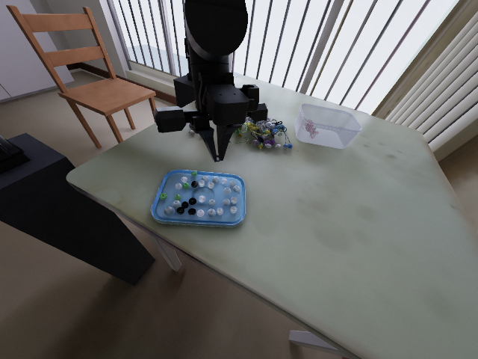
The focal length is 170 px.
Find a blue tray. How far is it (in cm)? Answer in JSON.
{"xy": [227, 222], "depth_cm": 29.1}
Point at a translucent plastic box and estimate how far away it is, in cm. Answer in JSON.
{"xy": [323, 126], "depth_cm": 44.5}
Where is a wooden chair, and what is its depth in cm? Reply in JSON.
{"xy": [115, 98], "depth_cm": 113.0}
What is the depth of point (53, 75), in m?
1.01
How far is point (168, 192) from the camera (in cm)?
31.5
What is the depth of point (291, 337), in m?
0.76
